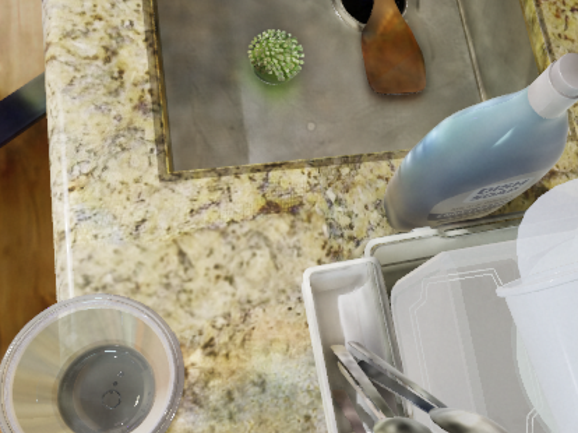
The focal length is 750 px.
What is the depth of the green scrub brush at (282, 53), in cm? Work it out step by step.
Actual size ≈ 6.1 cm
Opposite edges: (251, 63), (302, 48)
Apparent size = √((302 - 251)² + (63 - 48)²) = 53 px
Depth = focal length · actual size / apparent size = 750 · 6.1 / 53 = 86.3 cm
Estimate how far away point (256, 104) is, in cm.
86.0
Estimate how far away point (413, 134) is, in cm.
90.2
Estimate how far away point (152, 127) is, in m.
0.656
